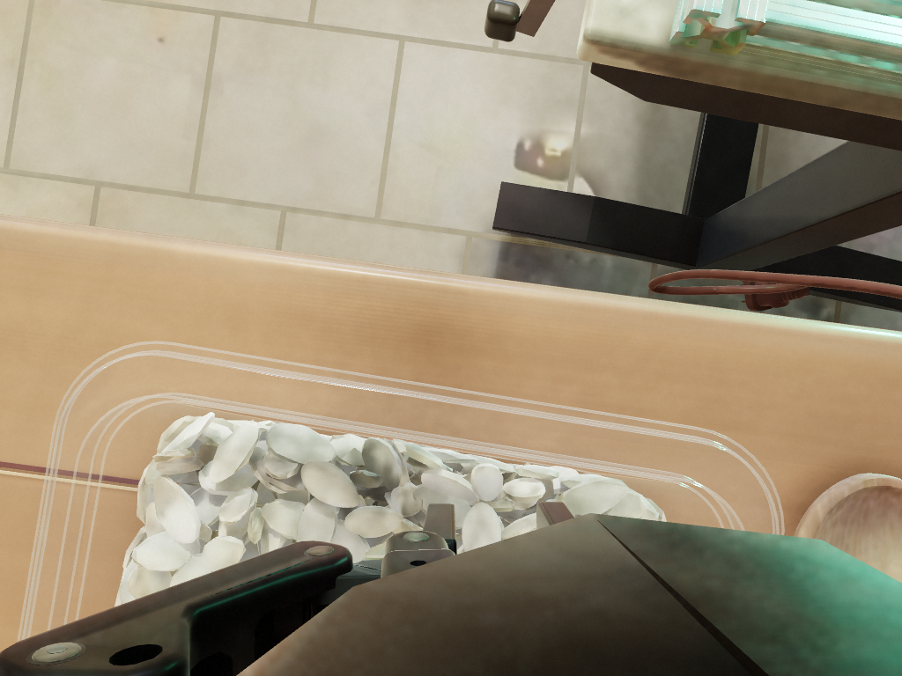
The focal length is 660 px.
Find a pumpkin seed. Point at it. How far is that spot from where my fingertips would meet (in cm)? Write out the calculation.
Where the fingertips would meet: at (494, 540), depth ≈ 17.1 cm
Pumpkin seed: at (313, 475), depth ≈ 17.8 cm
Ahead = object depth - fingertip depth = 17.8 - 17.1 = 0.7 cm
Right of the fingertips ≈ -4.8 cm
Down from the fingertips ≈ -1.5 cm
Distance = √(ahead² + right² + down²) = √(0.7² + (-4.8)² + (-1.5)²) = 5.1 cm
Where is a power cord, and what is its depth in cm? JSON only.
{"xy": [771, 289], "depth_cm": 43.7}
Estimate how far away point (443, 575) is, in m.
0.04
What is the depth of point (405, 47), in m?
1.11
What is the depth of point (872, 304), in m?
0.96
